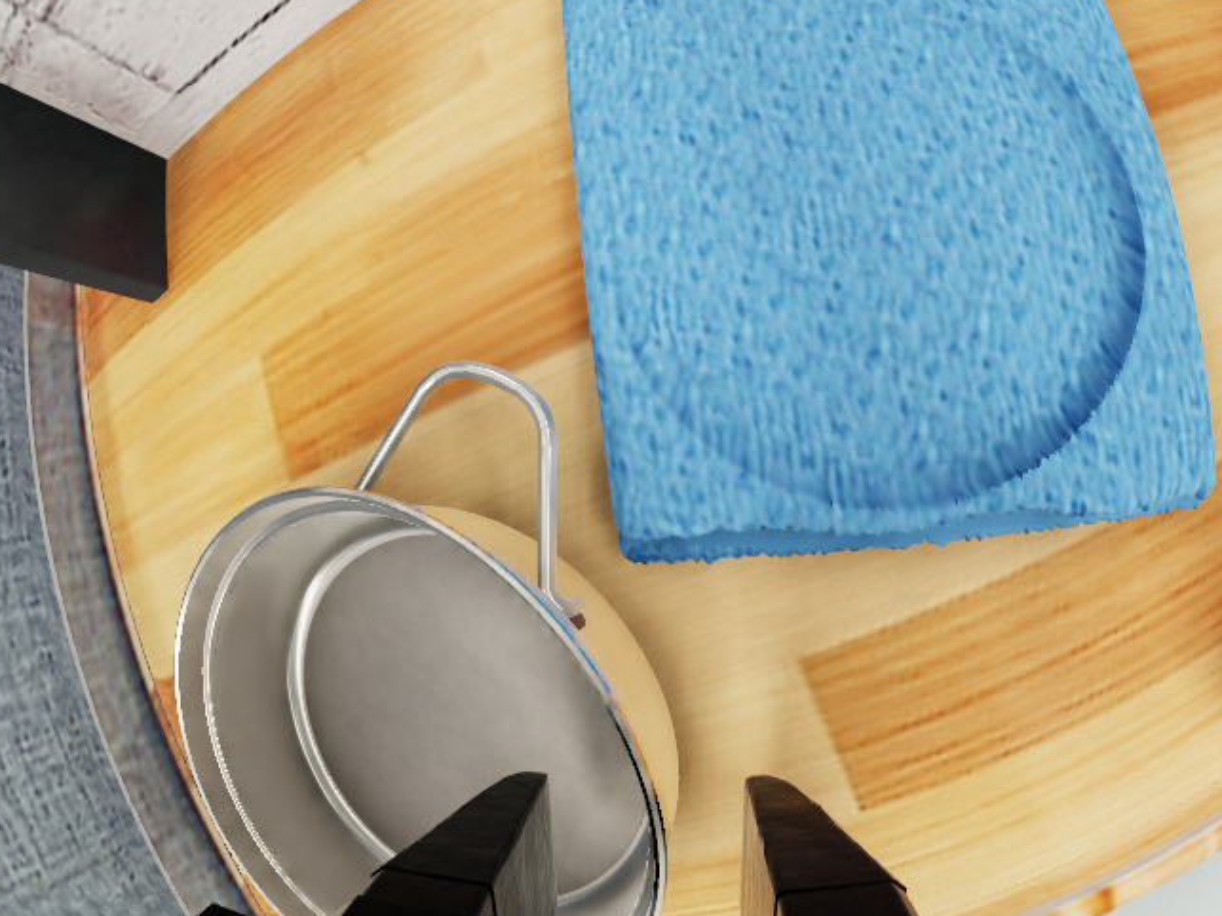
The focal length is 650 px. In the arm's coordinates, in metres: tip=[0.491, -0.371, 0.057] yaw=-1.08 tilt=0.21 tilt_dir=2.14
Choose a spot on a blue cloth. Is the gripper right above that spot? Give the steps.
Blue cloth: pixel (958, 297)
Going straight down, the gripper lands at: (669, 810)
Error right in the picture ≈ 0.047 m
Error up in the picture ≈ 0.086 m
Picture right, in the arm's axes = (cos(yaw), sin(yaw)) = (cos(-1.08), sin(-1.08)) = (0.471, -0.882)
Picture up, in the arm's axes = (-sin(yaw), cos(yaw)) = (0.882, 0.471)
Move = error right · picture right + error up · picture up = 0.047 · (0.471, -0.882) + 0.086 · (0.882, 0.471) = (0.098, -0.001) m
Goal = tip + move = (0.491, -0.371) + (0.098, -0.001) = (0.589, -0.372) m
Length of the move = √(0.098² + (-0.001)²) = 0.098 m
Lined up (within 0.02 m)? 0.098 ≥ 0.02, so no
